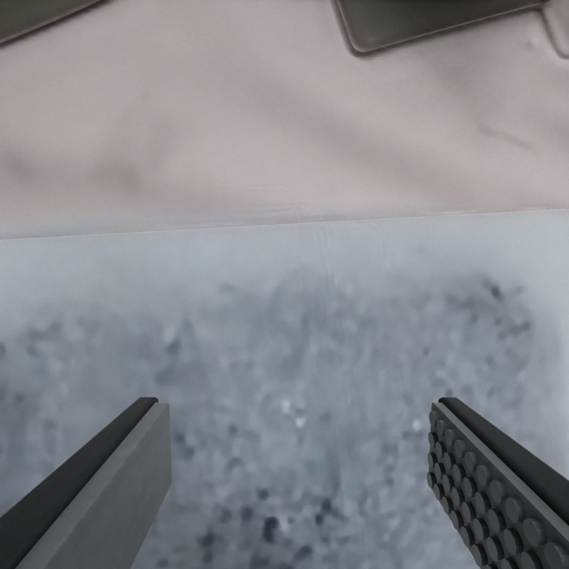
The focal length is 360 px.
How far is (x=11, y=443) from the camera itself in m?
0.15

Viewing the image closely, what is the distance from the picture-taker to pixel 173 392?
6.05 inches

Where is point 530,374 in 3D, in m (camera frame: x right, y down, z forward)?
(0.111, 0.041, 0.163)

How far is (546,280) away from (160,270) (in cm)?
17.6

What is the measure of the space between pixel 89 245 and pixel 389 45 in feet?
0.59

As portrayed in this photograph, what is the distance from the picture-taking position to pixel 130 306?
155 mm

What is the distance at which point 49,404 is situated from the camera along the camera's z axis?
0.15m

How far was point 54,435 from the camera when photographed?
150 millimetres

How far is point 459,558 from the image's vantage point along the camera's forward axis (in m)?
0.16

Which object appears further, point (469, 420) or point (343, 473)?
point (343, 473)

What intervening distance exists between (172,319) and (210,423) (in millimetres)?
47

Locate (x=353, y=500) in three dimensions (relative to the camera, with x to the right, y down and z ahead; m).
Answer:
(0.030, 0.093, 0.155)

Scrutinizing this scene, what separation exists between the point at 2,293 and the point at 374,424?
0.554 ft

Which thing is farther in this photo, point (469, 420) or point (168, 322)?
point (168, 322)

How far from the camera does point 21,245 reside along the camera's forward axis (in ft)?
0.51

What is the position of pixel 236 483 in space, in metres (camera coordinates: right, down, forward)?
(-0.020, 0.084, 0.153)

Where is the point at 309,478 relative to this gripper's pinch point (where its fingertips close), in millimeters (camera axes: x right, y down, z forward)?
(8, 47, 64)

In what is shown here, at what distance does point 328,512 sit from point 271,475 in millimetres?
29

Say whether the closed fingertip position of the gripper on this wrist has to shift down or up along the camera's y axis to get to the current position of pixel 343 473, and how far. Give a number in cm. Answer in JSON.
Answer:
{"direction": "down", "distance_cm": 4.5}

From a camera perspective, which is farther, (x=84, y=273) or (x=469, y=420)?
(x=84, y=273)

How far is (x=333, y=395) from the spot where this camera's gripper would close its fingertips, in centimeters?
7.1

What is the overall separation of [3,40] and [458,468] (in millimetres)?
258

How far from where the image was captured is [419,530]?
0.16 m

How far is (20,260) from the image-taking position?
0.504ft

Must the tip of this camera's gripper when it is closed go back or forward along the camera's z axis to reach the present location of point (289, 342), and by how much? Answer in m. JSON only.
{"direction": "forward", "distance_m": 0.068}
